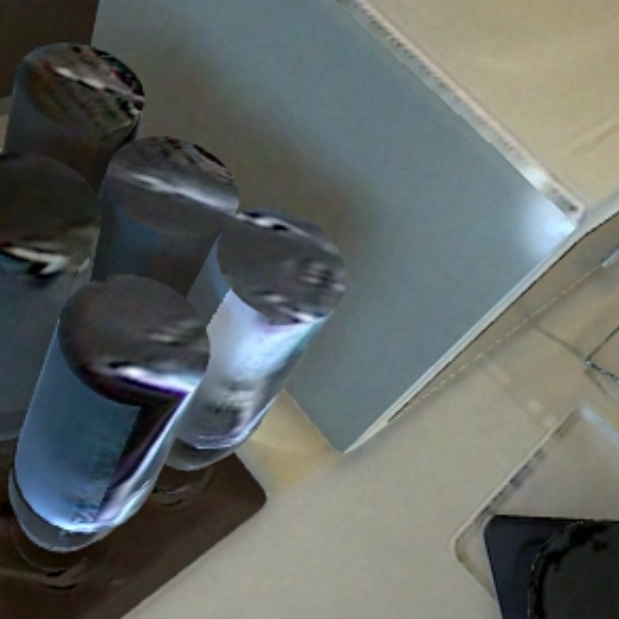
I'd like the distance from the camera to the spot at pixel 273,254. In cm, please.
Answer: Approximately 33.6 cm.
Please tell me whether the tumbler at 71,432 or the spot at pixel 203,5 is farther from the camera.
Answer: The spot at pixel 203,5.
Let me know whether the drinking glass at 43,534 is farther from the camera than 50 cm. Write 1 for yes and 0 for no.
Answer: 0
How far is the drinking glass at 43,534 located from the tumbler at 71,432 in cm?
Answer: Approximately 9.9 cm.
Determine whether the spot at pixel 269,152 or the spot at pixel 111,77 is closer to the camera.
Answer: The spot at pixel 111,77.
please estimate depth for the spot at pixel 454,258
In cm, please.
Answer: Approximately 39.5 cm.
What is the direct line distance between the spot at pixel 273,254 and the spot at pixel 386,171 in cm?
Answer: Approximately 9.4 cm.
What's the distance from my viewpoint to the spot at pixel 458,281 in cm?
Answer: Approximately 39.9 cm.
